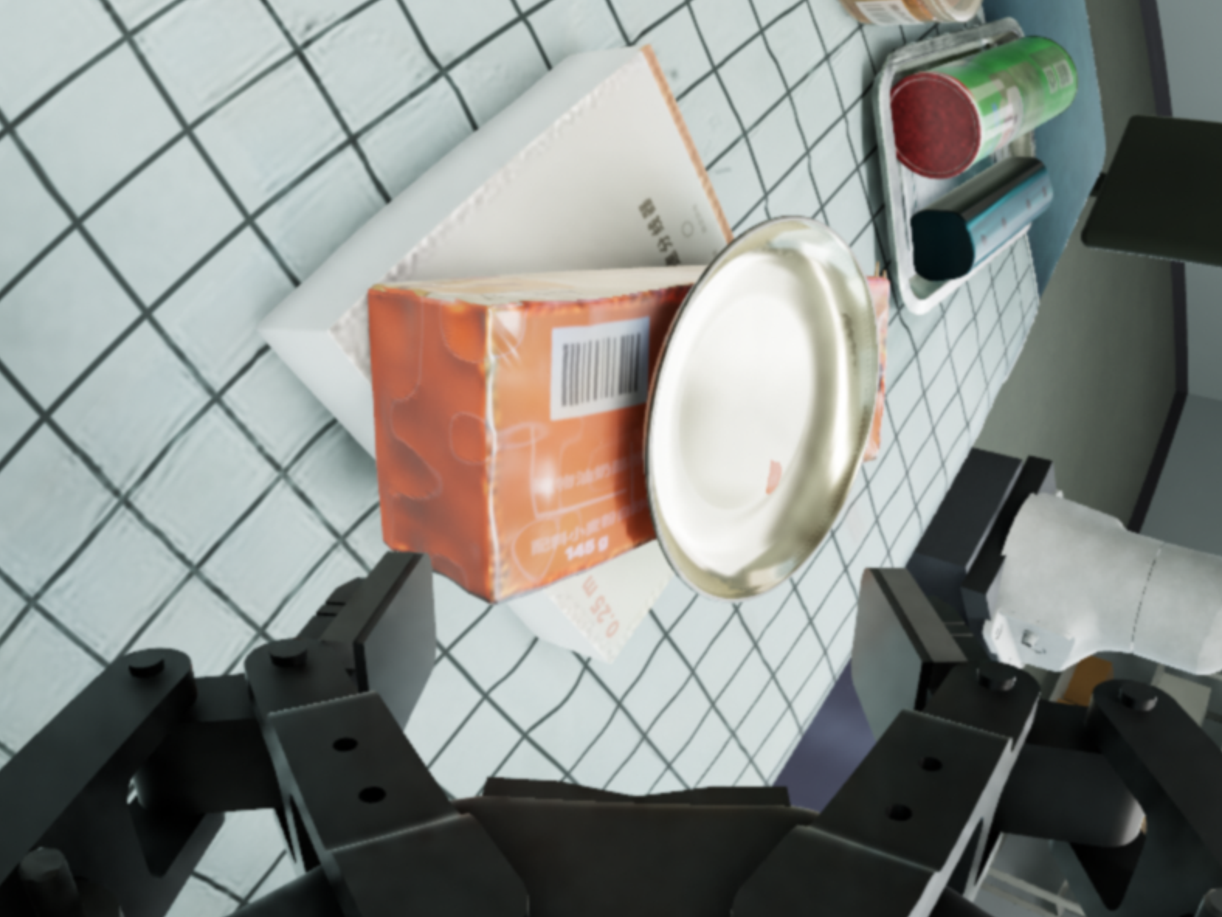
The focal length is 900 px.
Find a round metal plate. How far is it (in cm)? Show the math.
Position in the image: (717, 390)
Edges: (712, 600), (808, 217)
Size in pixels = sqrt((808 - 712)^2 + (600 - 217)^2) = 395 px
Physical size ≈ 13.7 cm
Depth = focal length * physical size / size in pixels = 900 * 13.7 / 395 = 31.2 cm
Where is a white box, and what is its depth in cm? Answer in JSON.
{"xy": [529, 190], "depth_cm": 29.4}
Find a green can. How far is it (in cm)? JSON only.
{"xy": [1005, 87], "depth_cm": 50.5}
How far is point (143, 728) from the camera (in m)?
0.089
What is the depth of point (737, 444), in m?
0.322
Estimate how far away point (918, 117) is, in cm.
50.4
